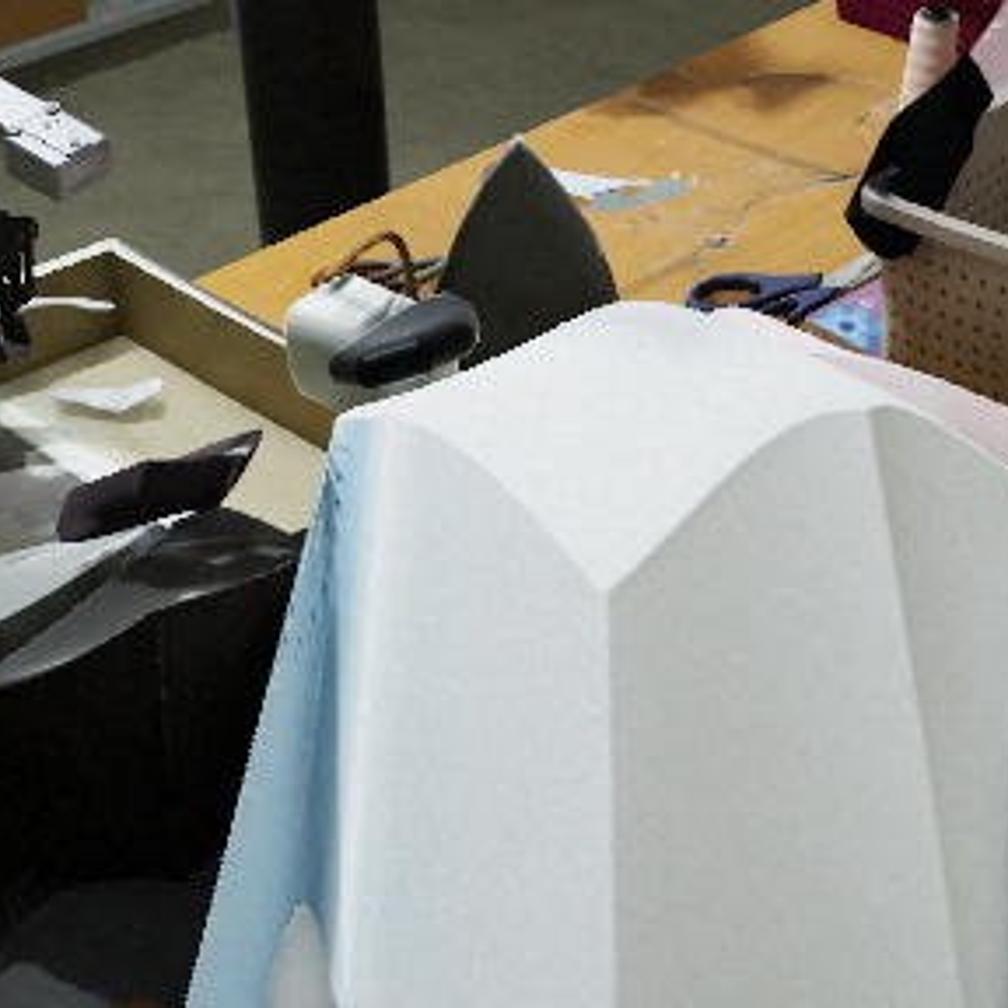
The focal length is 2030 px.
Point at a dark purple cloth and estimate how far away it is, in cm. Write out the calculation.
Position in the image: (166, 498)
Opposite edges: (59, 517), (247, 466)
Size in pixels = √((247 - 59)² + (517 - 466)²) = 195 px
Actual size ≈ 10.1 cm
Depth = focal length · actual size / size in pixels = 2030 · 10.1 / 195 = 105.1 cm
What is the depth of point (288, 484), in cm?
131.0
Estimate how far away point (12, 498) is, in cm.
128.3
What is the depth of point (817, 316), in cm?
150.0
